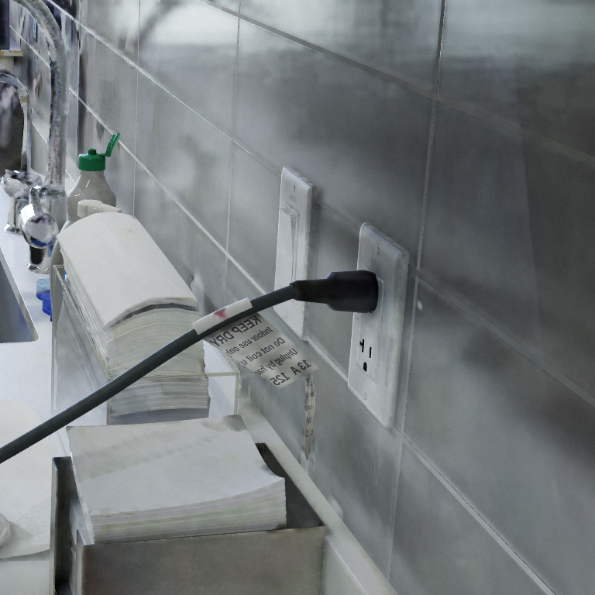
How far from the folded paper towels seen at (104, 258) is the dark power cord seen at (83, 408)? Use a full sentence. Between the dark power cord seen at (83, 408) and the folded paper towels seen at (104, 258), the distance is 382 mm.
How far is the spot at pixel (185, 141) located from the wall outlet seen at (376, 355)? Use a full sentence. Measured point to point, the spot at pixel (185, 141) and the wall outlet seen at (376, 355) are 534 mm apart.
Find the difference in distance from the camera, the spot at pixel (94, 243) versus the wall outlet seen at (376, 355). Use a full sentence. The camera's distance to the spot at pixel (94, 243) is greater than its distance to the wall outlet seen at (376, 355) by 366 mm.
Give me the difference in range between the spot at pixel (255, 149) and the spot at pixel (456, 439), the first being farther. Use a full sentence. Taking the spot at pixel (456, 439) as the reference, the spot at pixel (255, 149) is farther away by 343 mm.
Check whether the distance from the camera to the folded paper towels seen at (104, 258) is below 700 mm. No
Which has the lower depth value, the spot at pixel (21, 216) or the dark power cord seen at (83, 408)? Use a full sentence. Comparing the spot at pixel (21, 216) and the dark power cord seen at (83, 408), the smaller distance from the camera belongs to the dark power cord seen at (83, 408).
